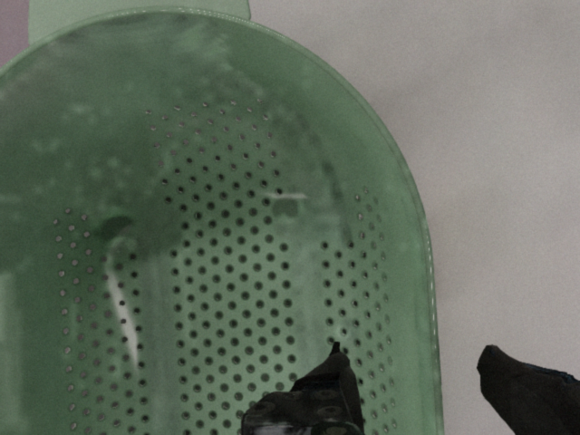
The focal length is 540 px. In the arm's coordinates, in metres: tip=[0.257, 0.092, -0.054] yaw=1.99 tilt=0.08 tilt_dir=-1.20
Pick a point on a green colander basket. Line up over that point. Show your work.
Green colander basket: pixel (93, 104)
Spot straight below the gripper: (406, 347)
Offset right in the picture ≈ -0.125 m
Offset up in the picture ≈ 0.105 m
Picture right, in the arm's axes = (cos(yaw), sin(yaw)) = (cos(1.99), sin(1.99)) = (-0.407, 0.913)
Picture up, in the arm's axes = (-sin(yaw), cos(yaw)) = (-0.913, -0.407)
Move = offset right × picture right + offset up × picture up = -0.125 × (-0.407, 0.913) + 0.105 × (-0.913, -0.407) = (-0.045, -0.157) m
Target = tip + move = (0.257, 0.092) + (-0.045, -0.157) = (0.212, -0.065) m
Length of the move = √((-0.045)² + (-0.157)²) = 0.163 m
Lined up already (within 0.02 m)? 0.163 ≥ 0.02, so no
